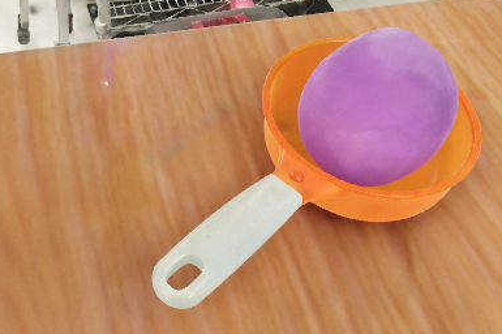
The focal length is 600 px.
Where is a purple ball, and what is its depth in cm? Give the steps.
Pixel: (370, 138)
Opposite edges: (309, 154), (447, 62)
Span in the image = √((447 - 309)² + (154 - 62)²) = 166 px
True span ≈ 6.4 cm
Depth = focal length × true span / span in the image = 600 × 6.4 / 166 = 23.1 cm
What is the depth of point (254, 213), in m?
0.203
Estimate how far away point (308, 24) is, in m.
0.335
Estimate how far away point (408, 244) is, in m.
0.240
